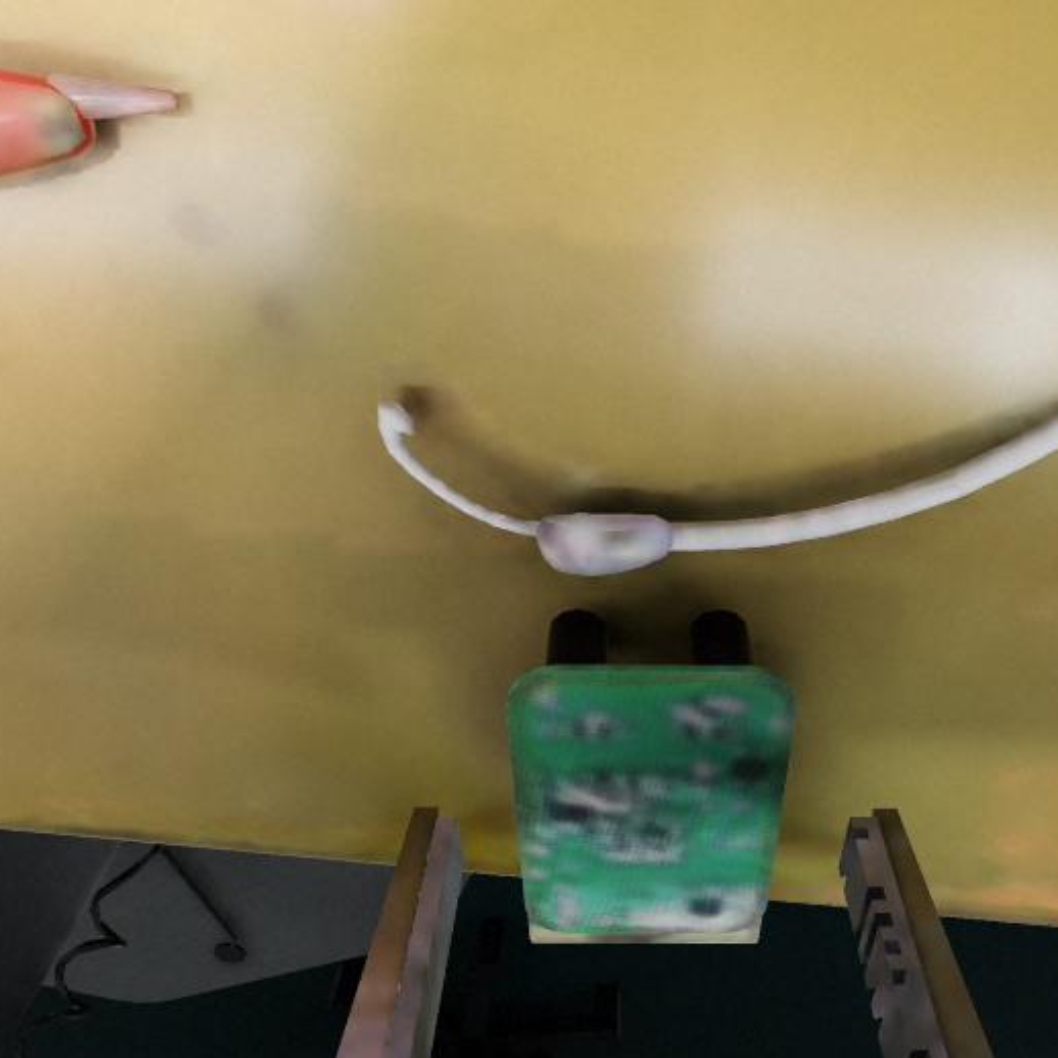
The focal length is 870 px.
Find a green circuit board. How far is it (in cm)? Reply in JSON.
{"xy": [683, 766], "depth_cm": 13.3}
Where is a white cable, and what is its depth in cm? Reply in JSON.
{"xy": [560, 544], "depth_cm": 12.2}
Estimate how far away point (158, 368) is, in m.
0.118
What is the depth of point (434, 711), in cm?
15.6
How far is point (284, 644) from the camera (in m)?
0.147
